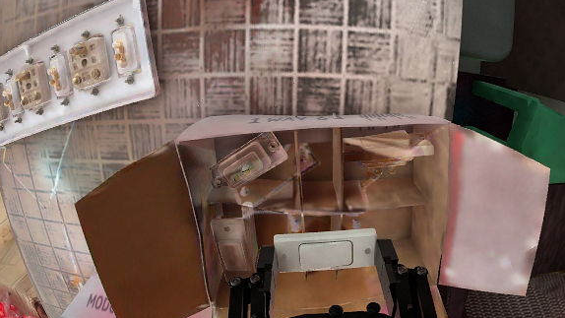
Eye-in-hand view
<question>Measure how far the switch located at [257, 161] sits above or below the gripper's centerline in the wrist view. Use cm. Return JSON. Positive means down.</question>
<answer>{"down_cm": -3.6}</answer>
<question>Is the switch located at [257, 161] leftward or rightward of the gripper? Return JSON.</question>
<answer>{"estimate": "left"}</answer>
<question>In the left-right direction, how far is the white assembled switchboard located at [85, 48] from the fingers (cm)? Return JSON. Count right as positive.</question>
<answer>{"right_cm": -17.5}</answer>
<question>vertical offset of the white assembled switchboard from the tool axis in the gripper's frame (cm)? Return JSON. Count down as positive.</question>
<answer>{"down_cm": -11.9}</answer>
